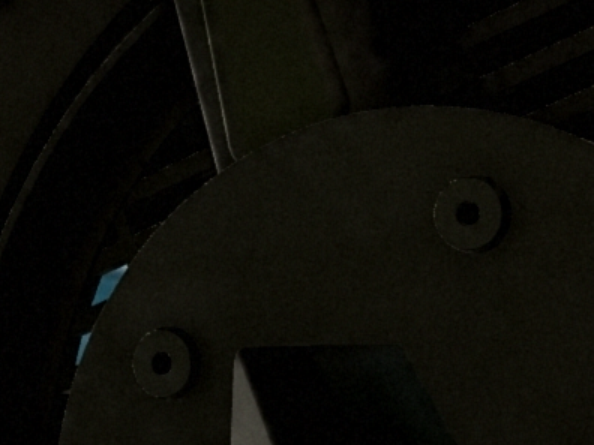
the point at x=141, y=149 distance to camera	0.262 m
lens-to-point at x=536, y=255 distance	0.209 m
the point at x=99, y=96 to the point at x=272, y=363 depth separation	0.096 m
